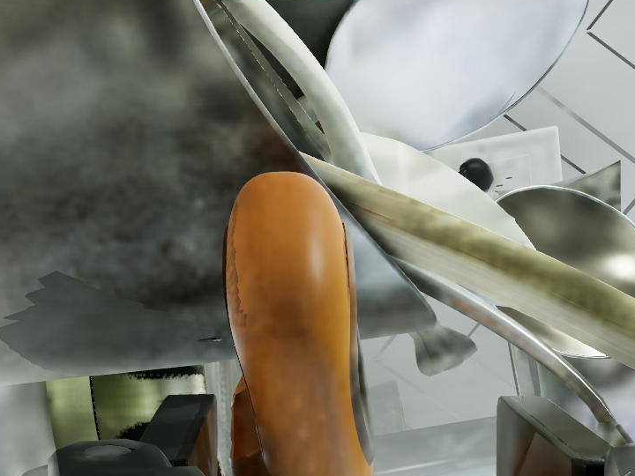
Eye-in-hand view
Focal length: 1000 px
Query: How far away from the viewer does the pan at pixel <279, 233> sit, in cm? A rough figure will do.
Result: 11 centimeters.
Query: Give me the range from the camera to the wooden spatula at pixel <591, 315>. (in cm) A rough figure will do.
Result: 14 centimeters.
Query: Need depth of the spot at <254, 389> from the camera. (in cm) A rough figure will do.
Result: 12 centimeters.
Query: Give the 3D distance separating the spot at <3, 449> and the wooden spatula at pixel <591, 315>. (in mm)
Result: 274 millimeters.
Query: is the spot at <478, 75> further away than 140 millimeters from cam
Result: Yes.
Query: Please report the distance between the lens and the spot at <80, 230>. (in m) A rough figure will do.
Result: 0.15 meters.
